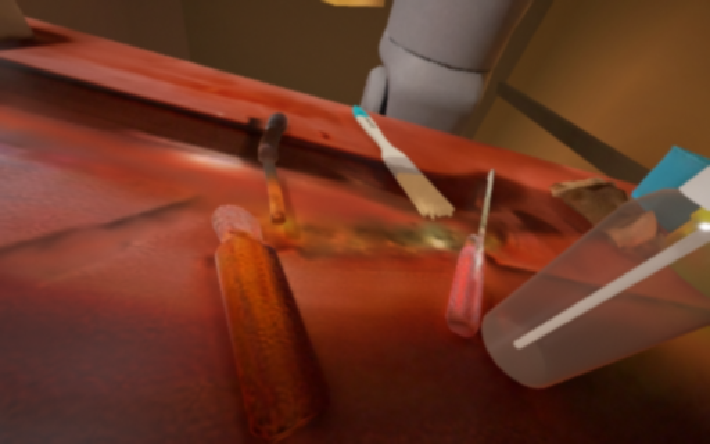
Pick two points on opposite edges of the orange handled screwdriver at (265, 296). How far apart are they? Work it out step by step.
Actual size ≈ 8.5 cm
Endpoints: (246, 211), (295, 431)
Size in the image = √((295 - 246)² + (431 - 211)²) = 225 px
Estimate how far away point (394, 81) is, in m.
0.45
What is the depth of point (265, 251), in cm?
10.5
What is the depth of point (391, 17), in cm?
44.7
